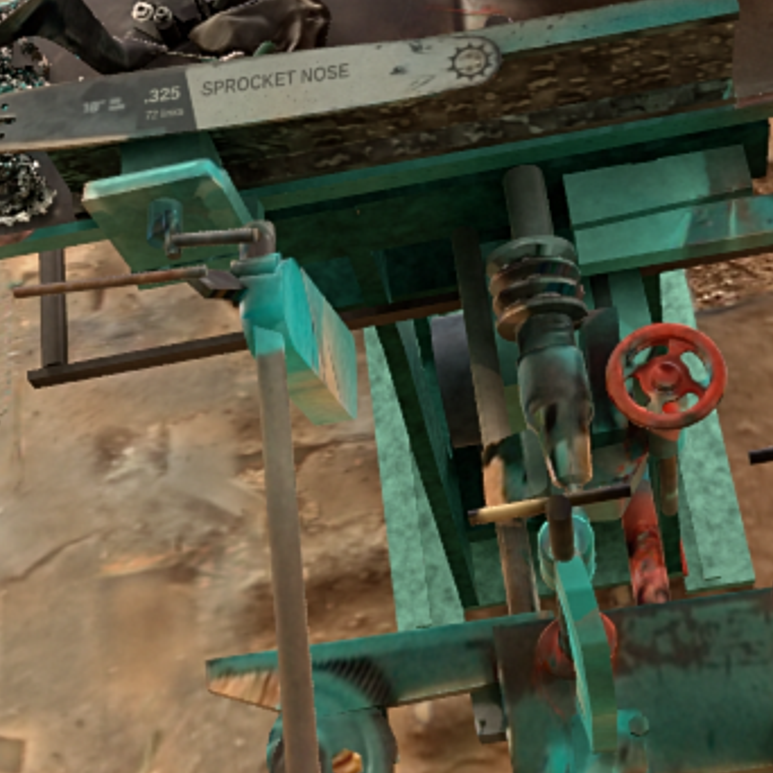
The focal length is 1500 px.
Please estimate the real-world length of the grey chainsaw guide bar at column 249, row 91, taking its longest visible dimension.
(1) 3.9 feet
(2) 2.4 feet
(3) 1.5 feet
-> 3
